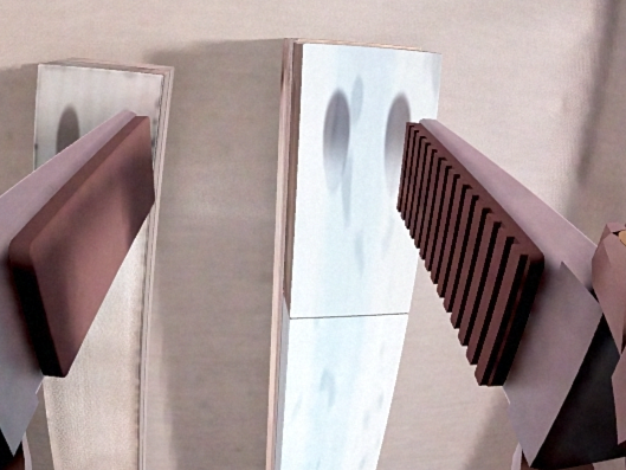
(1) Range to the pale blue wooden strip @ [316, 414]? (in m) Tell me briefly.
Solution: 0.190 m.
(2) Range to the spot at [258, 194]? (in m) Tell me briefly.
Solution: 0.216 m.
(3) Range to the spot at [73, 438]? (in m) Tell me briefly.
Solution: 0.201 m.
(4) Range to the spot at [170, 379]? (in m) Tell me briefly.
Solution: 0.245 m.
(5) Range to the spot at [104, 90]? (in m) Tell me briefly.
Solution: 0.150 m.
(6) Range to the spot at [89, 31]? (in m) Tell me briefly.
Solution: 0.176 m.
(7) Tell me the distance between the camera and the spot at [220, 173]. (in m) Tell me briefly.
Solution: It's 0.209 m away.
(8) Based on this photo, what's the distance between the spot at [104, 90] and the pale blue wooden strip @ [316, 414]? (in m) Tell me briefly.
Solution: Around 0.141 m.
